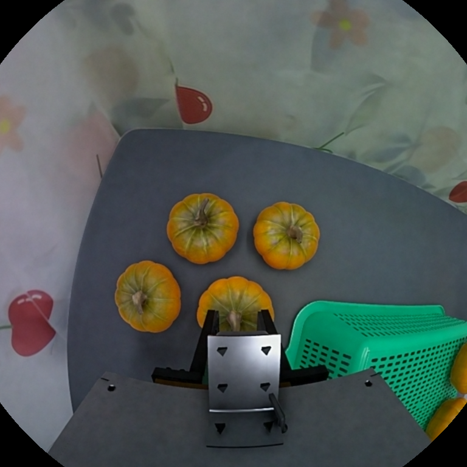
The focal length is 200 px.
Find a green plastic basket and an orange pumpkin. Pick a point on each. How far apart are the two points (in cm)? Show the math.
Green plastic basket: at (430, 330), depth ≈ 12.9 cm
Orange pumpkin: at (195, 225), depth ≈ 20.5 cm
Gap in the image plane ≈ 29.8 cm
Depth gap = 20.5 - 12.9 = 7.6 cm
Straight-line distance = √(gap in the image plane² + depth gap²) = √(29.8² + 7.6²) = 30.8 cm
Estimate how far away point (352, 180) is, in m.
0.275
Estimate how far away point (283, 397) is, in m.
0.064
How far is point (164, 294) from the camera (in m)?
0.185
